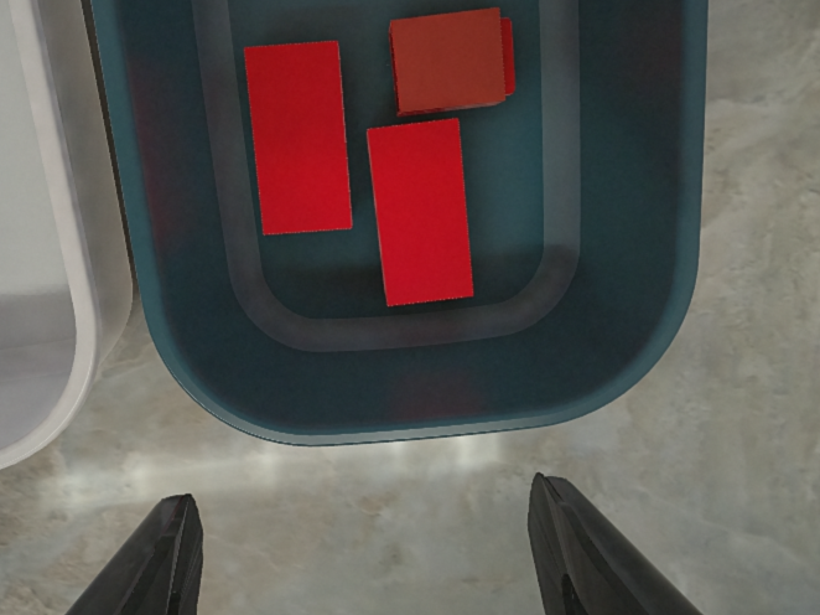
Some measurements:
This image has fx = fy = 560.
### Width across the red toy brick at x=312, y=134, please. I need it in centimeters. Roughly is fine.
3 cm or so.

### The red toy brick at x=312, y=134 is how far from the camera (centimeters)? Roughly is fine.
Roughly 19 cm.

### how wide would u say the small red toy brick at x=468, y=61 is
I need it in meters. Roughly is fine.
It measures about 0.04 m.

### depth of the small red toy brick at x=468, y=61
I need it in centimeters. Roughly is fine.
Its depth is about 20 cm.

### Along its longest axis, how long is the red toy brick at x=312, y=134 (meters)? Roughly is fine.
Around 0.06 m long.

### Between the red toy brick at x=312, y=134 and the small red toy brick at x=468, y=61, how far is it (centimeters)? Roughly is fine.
I'd say 6 cm.

